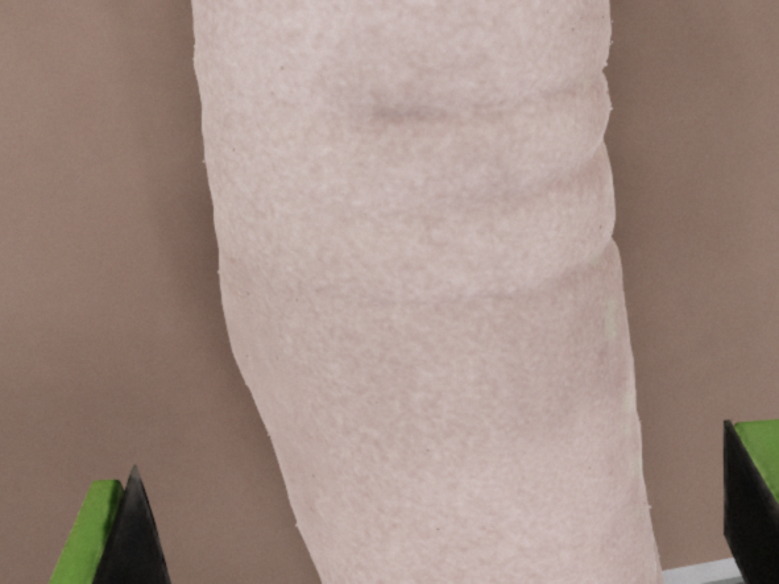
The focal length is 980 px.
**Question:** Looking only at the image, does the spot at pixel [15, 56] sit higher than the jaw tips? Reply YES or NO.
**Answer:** YES

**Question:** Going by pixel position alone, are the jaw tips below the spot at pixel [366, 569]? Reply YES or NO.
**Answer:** NO

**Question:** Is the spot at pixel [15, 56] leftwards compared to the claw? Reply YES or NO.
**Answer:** YES

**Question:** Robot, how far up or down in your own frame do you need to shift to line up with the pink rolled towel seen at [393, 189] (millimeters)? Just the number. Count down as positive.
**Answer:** -30

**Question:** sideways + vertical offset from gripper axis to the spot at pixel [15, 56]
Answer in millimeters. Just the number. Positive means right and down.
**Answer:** [-105, -33]

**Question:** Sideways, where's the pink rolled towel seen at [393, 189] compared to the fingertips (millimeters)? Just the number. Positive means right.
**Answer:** -7

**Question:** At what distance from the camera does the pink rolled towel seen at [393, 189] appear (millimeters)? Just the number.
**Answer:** 182

